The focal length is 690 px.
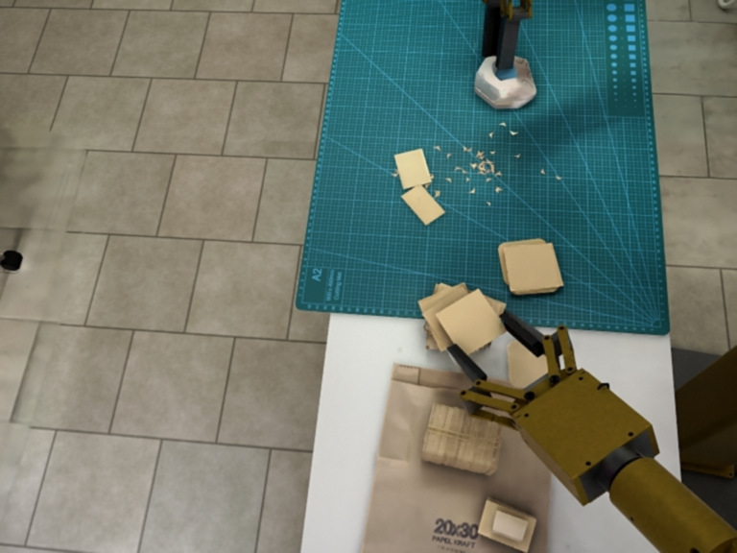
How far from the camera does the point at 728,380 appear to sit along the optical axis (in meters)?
1.387

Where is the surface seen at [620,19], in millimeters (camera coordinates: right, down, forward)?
(367, -374, 1008)

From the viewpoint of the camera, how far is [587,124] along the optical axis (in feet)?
3.085

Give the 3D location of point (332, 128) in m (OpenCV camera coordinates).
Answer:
(-0.050, -0.207, 0.967)

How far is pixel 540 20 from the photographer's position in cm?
101.7

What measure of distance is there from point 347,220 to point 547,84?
0.347 metres

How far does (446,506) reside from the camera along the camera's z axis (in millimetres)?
756

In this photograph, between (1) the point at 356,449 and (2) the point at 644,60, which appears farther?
(2) the point at 644,60

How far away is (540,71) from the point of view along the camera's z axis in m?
0.981

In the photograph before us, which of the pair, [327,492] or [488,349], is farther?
[488,349]

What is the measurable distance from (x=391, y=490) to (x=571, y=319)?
29.4 cm

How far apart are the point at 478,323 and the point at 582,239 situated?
0.198m

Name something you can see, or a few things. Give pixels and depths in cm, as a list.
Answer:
- small tan card (430, 208): 90.3 cm
- white corner punch (494, 92): 93.9 cm
- tan square card (474, 323): 78.4 cm

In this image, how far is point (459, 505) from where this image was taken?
756mm

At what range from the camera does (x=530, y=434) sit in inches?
24.36

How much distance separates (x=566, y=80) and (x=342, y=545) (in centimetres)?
68.2

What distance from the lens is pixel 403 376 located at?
0.818 metres

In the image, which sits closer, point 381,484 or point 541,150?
point 381,484
